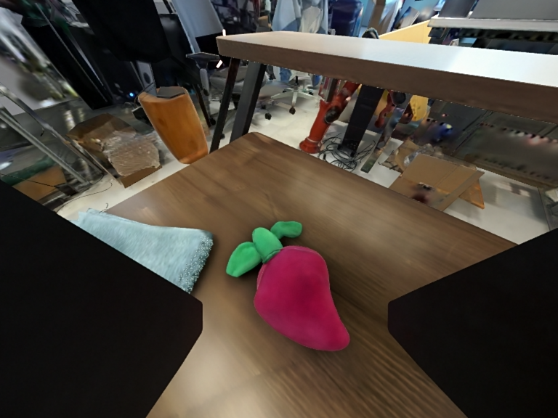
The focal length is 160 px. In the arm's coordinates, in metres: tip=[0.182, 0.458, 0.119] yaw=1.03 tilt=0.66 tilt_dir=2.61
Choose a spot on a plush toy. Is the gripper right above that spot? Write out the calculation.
Plush toy: at (286, 284)
Where the gripper would land: (289, 322)
Offset right in the image: about -0.002 m
Offset up in the image: about 0.020 m
Image right, in the arm's axes = (cos(yaw), sin(yaw)) = (cos(1.03), sin(1.03)) = (0.515, 0.857)
Image up, in the arm's axes = (-sin(yaw), cos(yaw)) = (-0.857, 0.515)
Move = offset right * image right + offset up * image up = -0.002 * (0.515, 0.857) + 0.020 * (-0.857, 0.515) = (-0.018, 0.009) m
Goal = tip + move = (0.182, 0.458) + (-0.018, 0.009) = (0.164, 0.467) m
Length of the move = sqrt((-0.018)^2 + 0.009^2) = 0.02012 m
Lined up (within 0.02 m)? 0.02012 >= 0.02, so no
